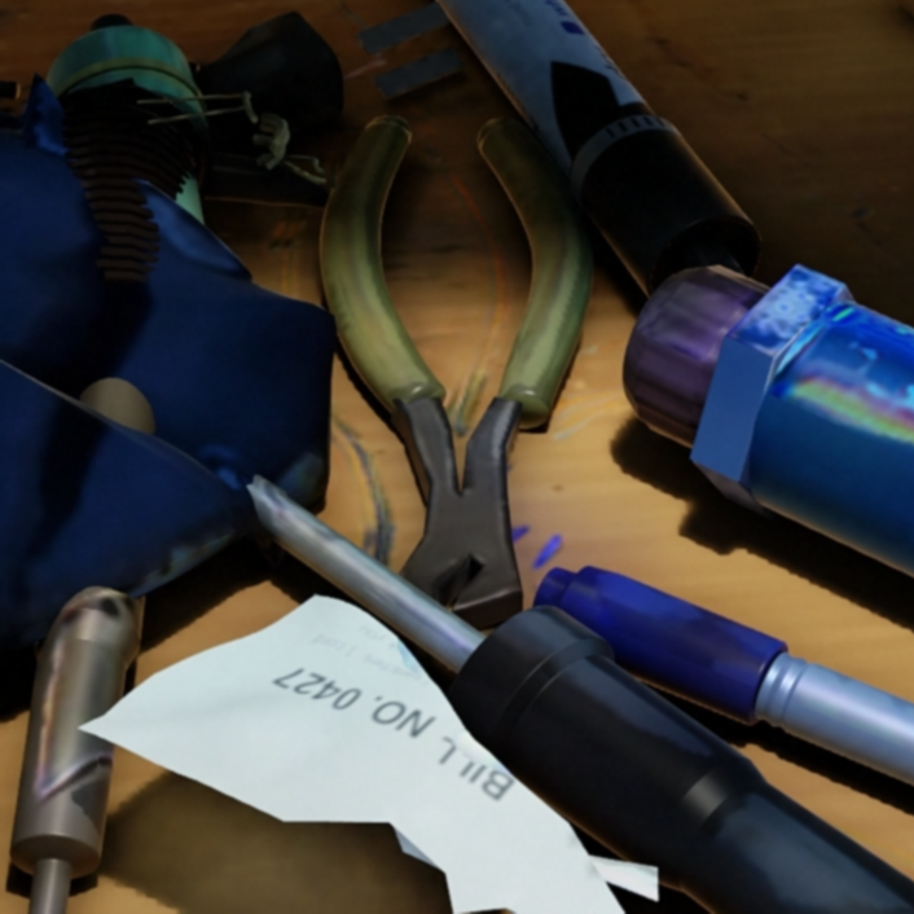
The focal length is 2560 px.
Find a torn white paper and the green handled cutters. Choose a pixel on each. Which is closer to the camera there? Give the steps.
Torn white paper: at (330, 726), depth ≈ 32.9 cm
Green handled cutters: at (486, 536), depth ≈ 38.0 cm
Compare the depths: 32.9 < 38.0
Closer: torn white paper
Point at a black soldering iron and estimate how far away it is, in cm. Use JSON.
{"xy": [657, 777], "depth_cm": 33.0}
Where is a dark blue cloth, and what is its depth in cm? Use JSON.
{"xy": [231, 418], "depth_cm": 38.2}
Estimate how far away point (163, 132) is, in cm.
41.6
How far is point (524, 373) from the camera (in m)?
0.402
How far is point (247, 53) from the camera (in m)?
0.452
